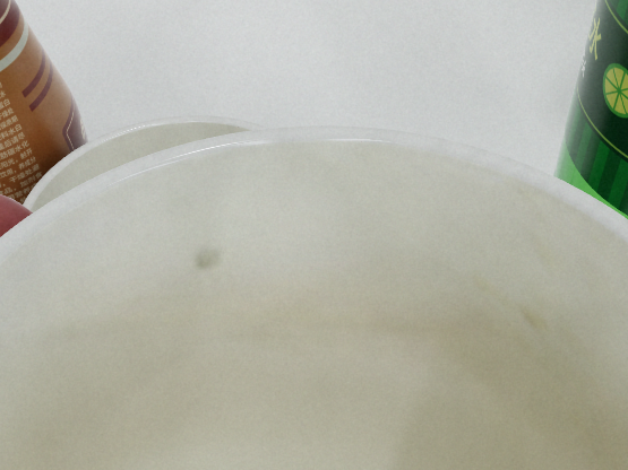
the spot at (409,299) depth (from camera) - 13.3 centimeters
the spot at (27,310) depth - 10.5 centimeters
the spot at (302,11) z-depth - 43.0 centimeters
